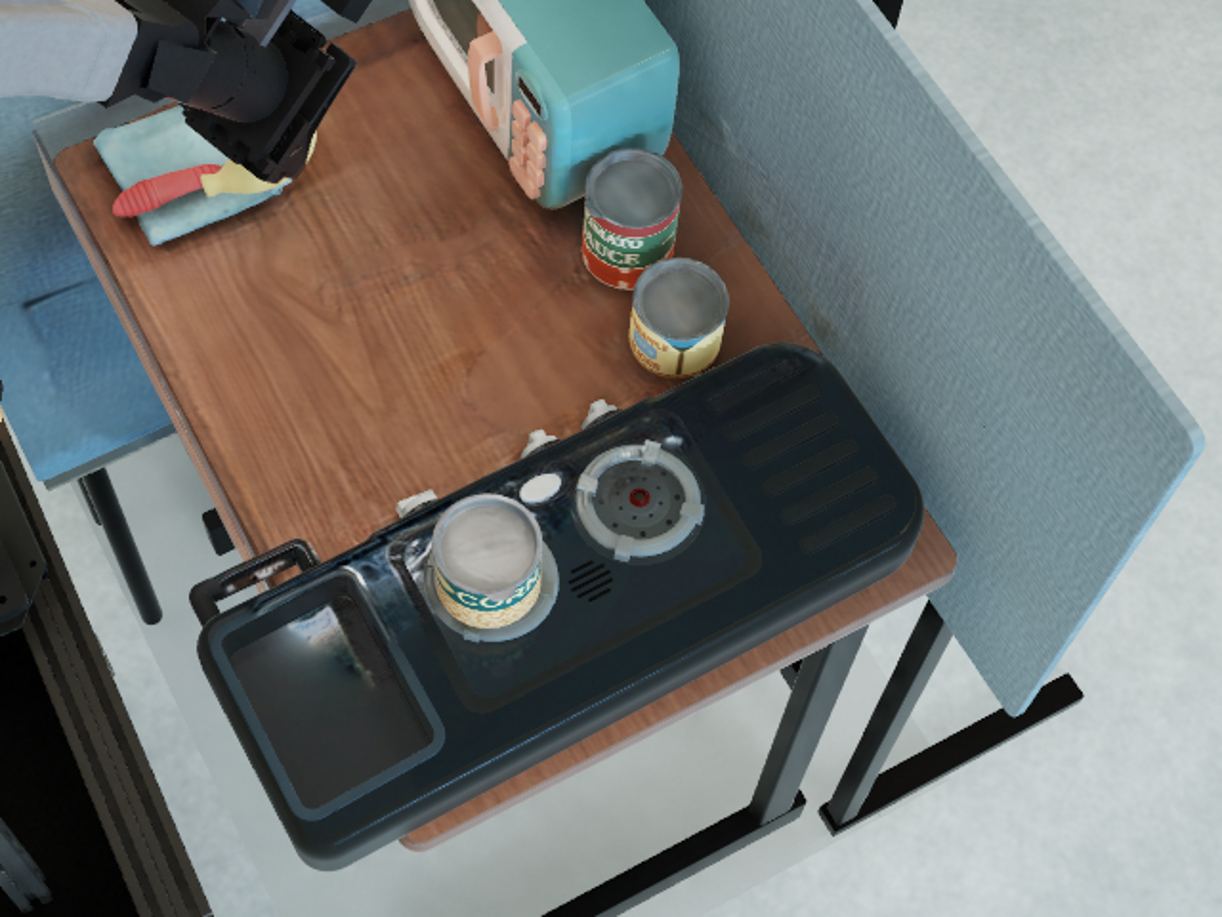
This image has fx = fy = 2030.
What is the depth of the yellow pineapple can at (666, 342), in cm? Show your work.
Physical span: about 6.3 cm
Edges: (628, 336), (717, 352)
Span in pixels = sqrt((717 - 628)^2 + (352 - 336)^2) = 90 px
Distance = focal length * physical span / span in pixels = 2030 * 6.3 / 90 = 142.1 cm
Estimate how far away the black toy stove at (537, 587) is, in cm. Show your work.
Physical span: about 46.1 cm
Edges: (239, 742), (870, 415)
Span in pixels = sqrt((870 - 239)^2 + (742 - 415)^2) = 711 px
Distance = focal length * physical span / span in pixels = 2030 * 46.1 / 711 = 131.6 cm
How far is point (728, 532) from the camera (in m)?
1.315
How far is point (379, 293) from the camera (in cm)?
143.1
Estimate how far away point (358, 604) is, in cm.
130.4
